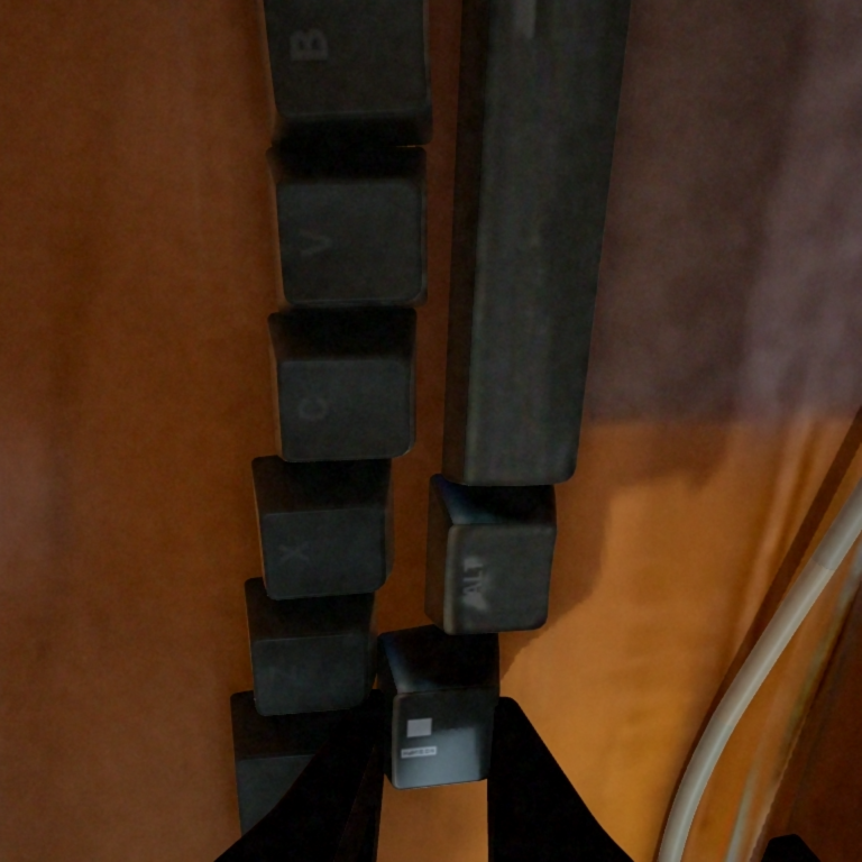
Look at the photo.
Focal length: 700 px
**What's the sideways correction so the jaws line up with the grey cable at (798, 605)? Measure in m. Return JSON. Positive means left.**
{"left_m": -0.060}

**Report the distance the grey cable at (798, 605) lies ahead of the fingertips along the gripper's heading. Measure in m. Return JSON.**
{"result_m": 0.021}

**The grey cable at (798, 605): how far above or below the gripper axis, as the wrist camera sees it? Measure in m. Return JSON. Count down as positive.**
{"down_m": -0.008}

